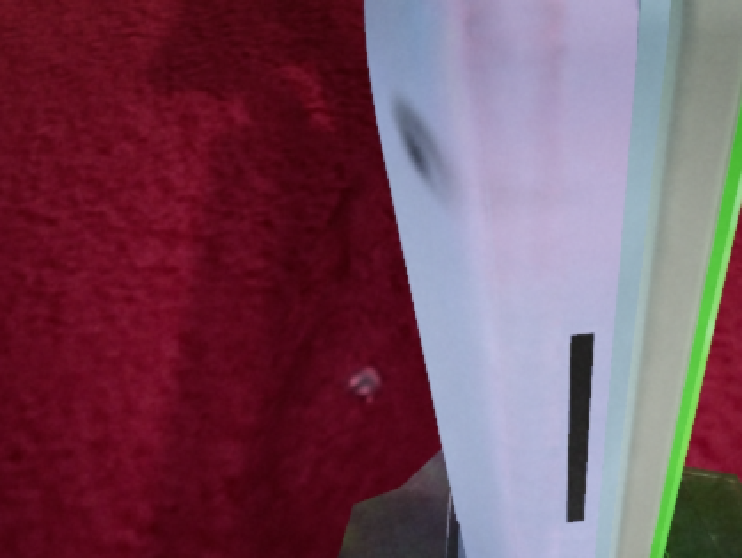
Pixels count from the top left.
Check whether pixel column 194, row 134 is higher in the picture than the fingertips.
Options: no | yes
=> yes
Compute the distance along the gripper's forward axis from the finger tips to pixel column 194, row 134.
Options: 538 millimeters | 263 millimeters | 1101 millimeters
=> 263 millimeters
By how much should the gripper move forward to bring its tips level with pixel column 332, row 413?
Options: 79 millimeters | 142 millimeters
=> 142 millimeters
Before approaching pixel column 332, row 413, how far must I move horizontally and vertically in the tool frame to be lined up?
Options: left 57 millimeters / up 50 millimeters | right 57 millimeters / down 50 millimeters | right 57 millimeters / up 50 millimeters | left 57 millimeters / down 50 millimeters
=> left 57 millimeters / down 50 millimeters
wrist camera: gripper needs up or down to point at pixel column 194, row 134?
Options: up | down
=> up
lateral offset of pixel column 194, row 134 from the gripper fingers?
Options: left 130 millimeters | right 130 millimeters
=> left 130 millimeters
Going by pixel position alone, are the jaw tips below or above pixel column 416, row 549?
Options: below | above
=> above
